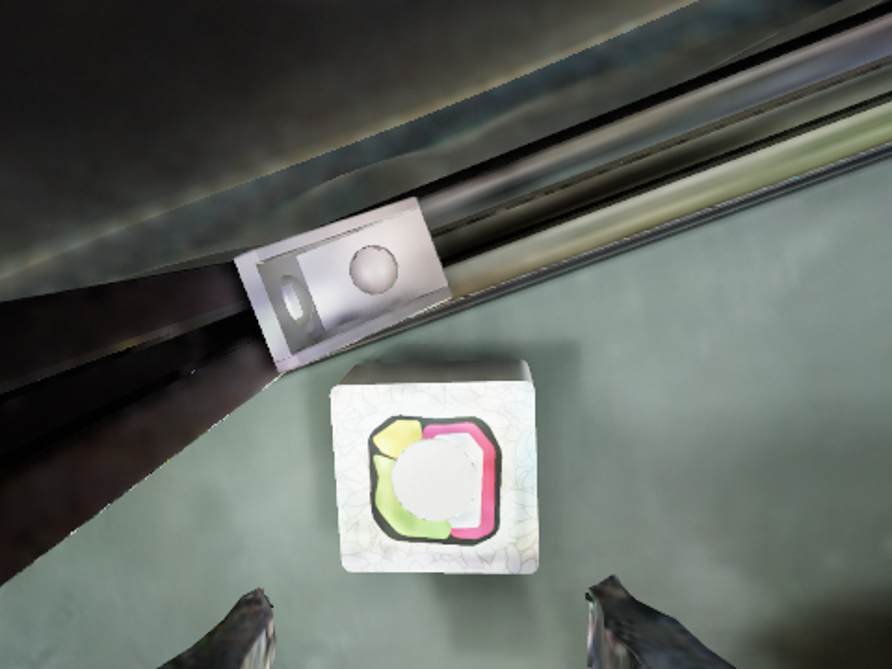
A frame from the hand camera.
Prompt: State whether pixel (367, 485) appears left or right of the gripper.
Response: left

Prompt: What forward distance along the approach axis separates the fingertips from pixel (459, 543)?
Response: 15 millimetres

Prompt: With a tolerance of 19 millimetres, is the gripper pointed at pixel (459, 543)? Answer yes or no.
Response: yes

Prompt: how much further forward from the gripper tips to pixel (367, 485)
Response: 21 millimetres

